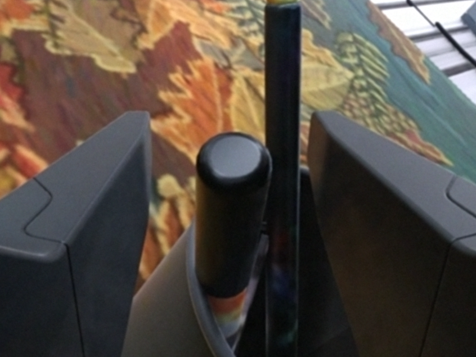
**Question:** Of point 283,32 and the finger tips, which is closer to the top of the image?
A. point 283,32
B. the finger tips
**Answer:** A

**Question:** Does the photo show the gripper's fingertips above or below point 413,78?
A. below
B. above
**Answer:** A

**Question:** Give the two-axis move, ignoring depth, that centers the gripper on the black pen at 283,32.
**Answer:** right 1.6 centimeters; up 0.5 centimeters

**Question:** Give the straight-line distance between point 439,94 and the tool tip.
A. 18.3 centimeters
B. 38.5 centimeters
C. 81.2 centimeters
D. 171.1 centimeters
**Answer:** B

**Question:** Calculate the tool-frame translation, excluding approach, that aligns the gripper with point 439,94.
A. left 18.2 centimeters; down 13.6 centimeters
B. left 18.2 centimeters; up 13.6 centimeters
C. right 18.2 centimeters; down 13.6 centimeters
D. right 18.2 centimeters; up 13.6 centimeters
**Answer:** C

